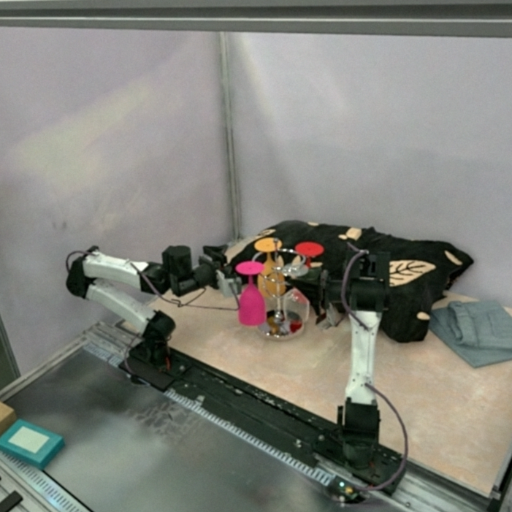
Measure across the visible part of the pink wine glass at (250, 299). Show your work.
Actual size ≈ 18.2 cm
Endpoints: (249, 261), (252, 325)
Size in pixels = √((252 - 249)² + (325 - 261)²) = 64 px
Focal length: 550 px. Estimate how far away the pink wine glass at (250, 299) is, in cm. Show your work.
Depth = focal length × actual size / size in pixels = 550 × 18.2 / 64 = 156.4 cm
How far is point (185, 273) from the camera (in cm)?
135.6
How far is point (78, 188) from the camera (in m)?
1.59
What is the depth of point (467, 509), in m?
1.11
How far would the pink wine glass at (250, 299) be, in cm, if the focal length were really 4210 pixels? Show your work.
Depth = focal length × actual size / size in pixels = 4210 × 18.2 / 64 = 1197.2 cm
